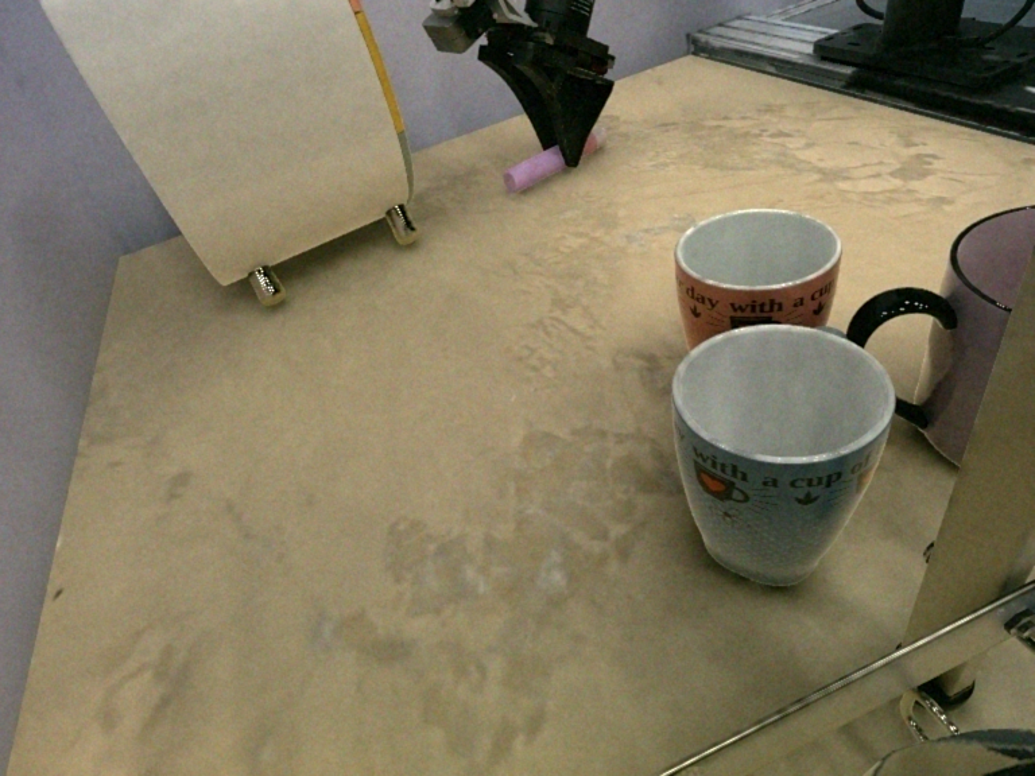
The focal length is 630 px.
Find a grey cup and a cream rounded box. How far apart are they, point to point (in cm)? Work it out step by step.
Grey cup: at (793, 408), depth ≈ 25.2 cm
Cream rounded box: at (209, 97), depth ≈ 39.4 cm
Difference across the image ≈ 35.9 cm
Depth difference = 39.4 - 25.2 = 14.2 cm
Straight-line distance = √(difference across the image² + depth difference²) = √(35.9² + 14.2²) = 38.6 cm
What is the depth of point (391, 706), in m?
0.248
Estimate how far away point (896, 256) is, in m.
0.395
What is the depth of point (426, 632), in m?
0.268
